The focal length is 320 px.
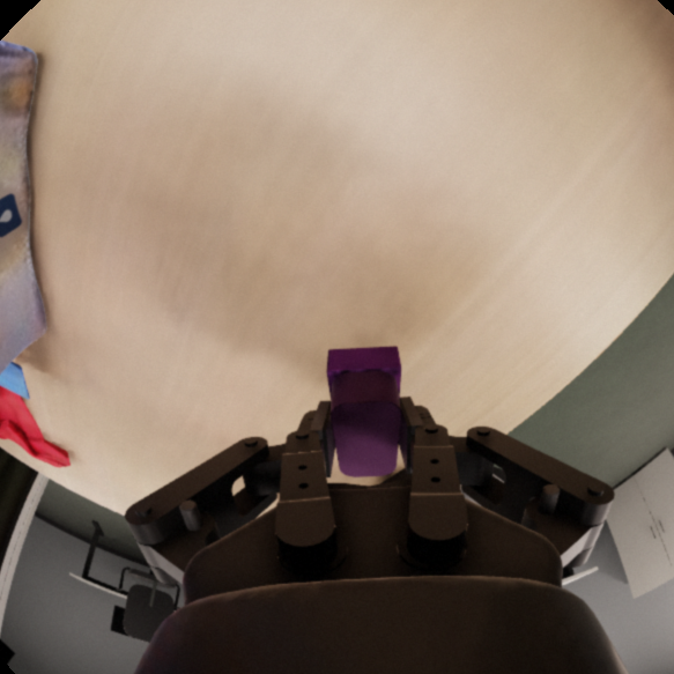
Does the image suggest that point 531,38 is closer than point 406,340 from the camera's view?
Yes

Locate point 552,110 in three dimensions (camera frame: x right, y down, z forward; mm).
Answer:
(109, -119, 110)

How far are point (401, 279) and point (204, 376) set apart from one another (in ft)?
0.495

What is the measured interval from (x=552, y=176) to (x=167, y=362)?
272 mm

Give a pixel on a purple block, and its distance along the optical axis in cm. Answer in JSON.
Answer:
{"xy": [376, 422], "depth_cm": 12.7}

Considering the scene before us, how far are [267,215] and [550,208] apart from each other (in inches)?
6.12

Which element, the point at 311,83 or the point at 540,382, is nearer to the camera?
the point at 311,83

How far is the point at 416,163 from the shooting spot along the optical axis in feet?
0.444

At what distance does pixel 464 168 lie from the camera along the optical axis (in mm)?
135

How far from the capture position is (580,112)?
107mm

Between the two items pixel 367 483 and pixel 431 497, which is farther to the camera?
pixel 367 483

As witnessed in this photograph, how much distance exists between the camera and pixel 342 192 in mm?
145

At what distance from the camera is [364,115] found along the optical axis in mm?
122

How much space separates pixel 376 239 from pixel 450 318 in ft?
0.227

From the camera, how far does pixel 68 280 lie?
165 millimetres

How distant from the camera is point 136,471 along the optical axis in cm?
31.3

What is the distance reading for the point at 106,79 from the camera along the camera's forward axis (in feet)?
0.317

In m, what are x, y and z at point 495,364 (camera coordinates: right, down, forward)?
(0.115, 0.019, 0.212)
